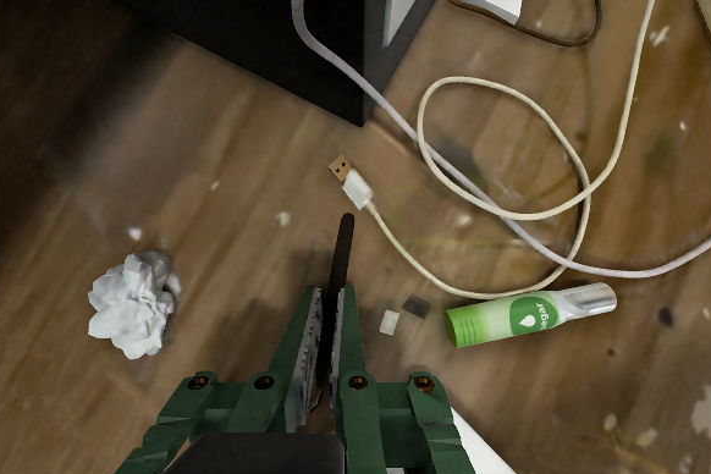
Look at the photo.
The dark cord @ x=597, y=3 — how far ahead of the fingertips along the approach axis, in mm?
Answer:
92mm
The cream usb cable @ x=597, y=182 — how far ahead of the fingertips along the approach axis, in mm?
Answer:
11mm
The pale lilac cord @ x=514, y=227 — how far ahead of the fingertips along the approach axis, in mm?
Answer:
13mm
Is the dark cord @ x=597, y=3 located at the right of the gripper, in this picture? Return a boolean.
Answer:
true
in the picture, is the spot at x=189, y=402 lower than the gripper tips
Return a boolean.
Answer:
true
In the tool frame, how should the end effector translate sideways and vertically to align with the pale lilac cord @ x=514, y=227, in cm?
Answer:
9.6cm right, then 4.0cm up
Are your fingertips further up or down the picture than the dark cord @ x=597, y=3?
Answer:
down
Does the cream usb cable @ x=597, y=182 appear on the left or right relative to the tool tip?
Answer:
right
